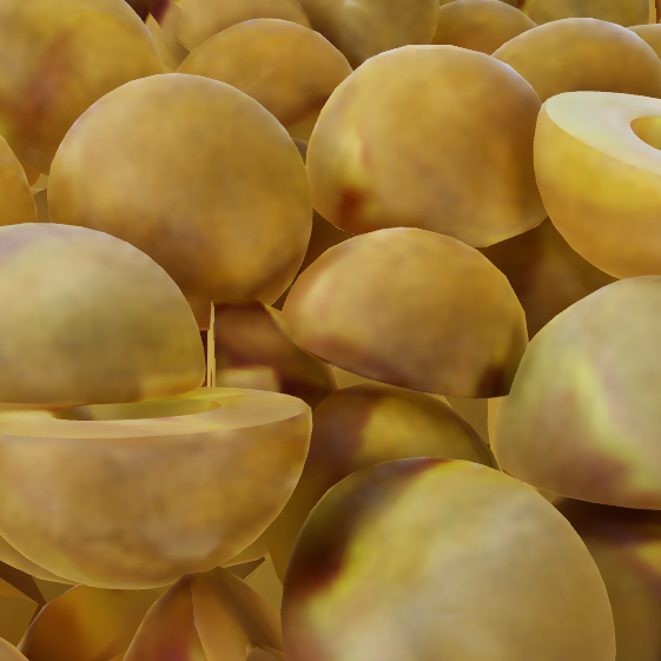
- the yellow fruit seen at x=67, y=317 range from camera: 0.160 m
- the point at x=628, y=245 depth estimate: 0.202 m
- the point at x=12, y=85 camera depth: 0.230 m
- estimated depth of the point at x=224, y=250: 0.205 m
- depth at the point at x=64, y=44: 0.232 m
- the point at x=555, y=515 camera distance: 0.160 m
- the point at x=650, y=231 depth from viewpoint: 0.196 m
